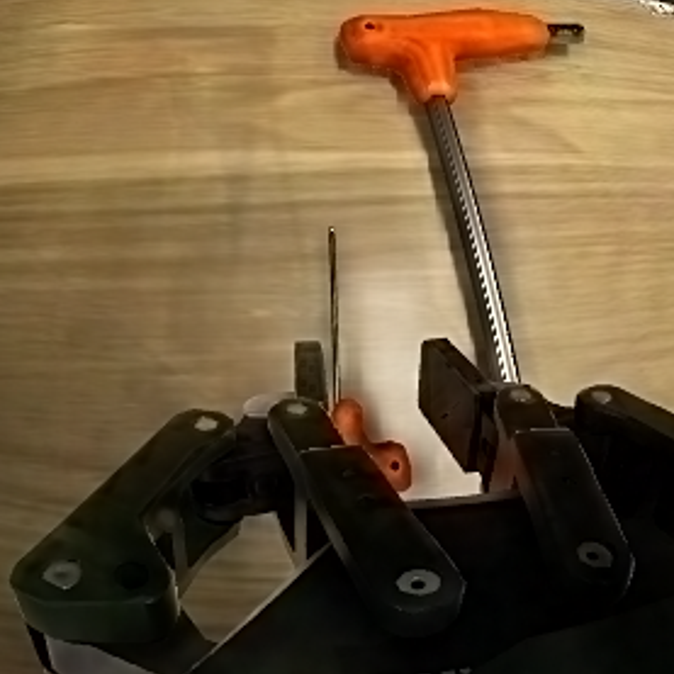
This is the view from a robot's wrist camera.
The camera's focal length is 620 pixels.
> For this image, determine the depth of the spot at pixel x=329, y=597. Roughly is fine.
8 cm.
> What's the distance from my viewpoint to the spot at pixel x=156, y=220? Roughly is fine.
23 cm.
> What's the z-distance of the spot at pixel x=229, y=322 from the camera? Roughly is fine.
22 cm.
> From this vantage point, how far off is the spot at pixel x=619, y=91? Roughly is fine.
27 cm.
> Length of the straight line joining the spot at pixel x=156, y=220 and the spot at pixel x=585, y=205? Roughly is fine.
18 cm.
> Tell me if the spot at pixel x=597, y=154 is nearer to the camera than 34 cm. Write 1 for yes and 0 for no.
1
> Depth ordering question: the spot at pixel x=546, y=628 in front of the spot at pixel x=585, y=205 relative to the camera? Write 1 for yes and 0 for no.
1
